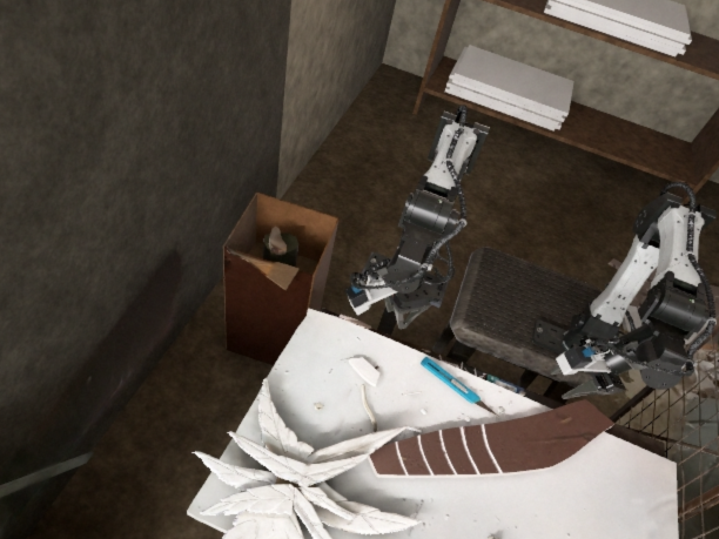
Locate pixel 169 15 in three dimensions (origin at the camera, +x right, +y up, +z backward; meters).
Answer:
(-0.373, 0.499, -1.042)

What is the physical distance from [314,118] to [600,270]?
1387mm

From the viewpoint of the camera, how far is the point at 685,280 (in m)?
0.867

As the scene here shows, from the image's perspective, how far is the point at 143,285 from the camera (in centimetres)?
136.7

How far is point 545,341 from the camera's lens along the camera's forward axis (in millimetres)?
1271

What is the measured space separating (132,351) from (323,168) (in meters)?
1.245

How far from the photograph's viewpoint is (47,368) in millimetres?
1105

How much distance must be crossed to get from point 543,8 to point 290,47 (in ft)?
4.176

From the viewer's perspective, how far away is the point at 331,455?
0.971m

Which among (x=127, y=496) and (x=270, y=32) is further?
(x=270, y=32)

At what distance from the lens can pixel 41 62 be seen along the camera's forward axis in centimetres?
79.4

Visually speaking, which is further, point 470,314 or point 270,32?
point 270,32

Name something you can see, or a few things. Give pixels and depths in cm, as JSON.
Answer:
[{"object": "white palm leaves", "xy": [270, 513], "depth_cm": 88.9}, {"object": "rusty wire mesh fence", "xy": [717, 498], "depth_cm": 99.3}, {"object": "brown palm trunk", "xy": [578, 419], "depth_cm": 113.1}, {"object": "blue utility knife", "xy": [441, 375], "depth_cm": 114.8}, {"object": "white offcut block", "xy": [370, 371], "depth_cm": 112.3}]

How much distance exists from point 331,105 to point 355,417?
5.606 ft

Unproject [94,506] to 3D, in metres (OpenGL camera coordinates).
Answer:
(-0.679, -0.608, -1.361)

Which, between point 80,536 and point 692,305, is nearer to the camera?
point 692,305

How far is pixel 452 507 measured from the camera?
98.0 cm

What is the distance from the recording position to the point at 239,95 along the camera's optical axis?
1468 mm
